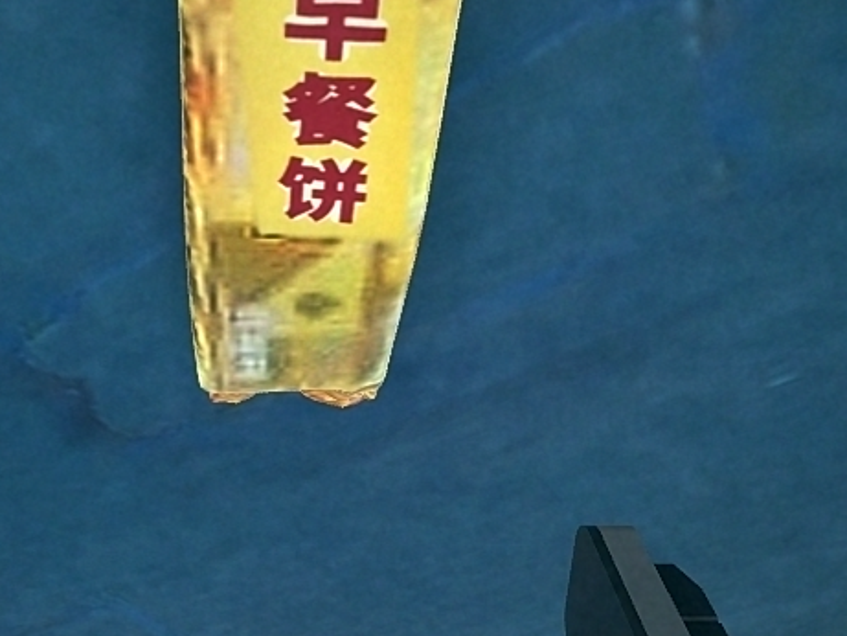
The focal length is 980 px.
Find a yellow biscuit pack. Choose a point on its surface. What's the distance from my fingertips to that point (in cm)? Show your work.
Where the fingertips would meet: at (277, 547), depth: about 14.8 cm
Yellow biscuit pack: at (322, 26), depth: about 19.5 cm
Forward = object depth - fingertip depth = 19.5 - 14.8 = 4.7 cm
Right of the fingertips: about 0.8 cm
Down from the fingertips: about -9.2 cm
Straight-line distance = sqrt(forward^2 + right^2 + down^2) = sqrt(4.7^2 + 0.8^2 + (-9.2)^2) = 10.4 cm
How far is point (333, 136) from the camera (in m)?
0.216
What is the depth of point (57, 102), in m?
0.257
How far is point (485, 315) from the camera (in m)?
0.319
